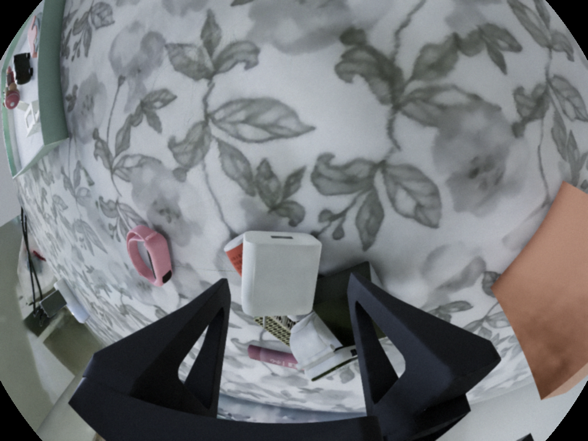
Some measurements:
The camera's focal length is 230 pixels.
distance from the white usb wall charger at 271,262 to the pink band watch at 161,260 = 4in
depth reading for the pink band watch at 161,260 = 6in
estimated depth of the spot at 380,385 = 3in
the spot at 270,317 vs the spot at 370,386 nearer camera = the spot at 370,386
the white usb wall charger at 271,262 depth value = 4in
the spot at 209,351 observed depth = 3in
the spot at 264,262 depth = 4in
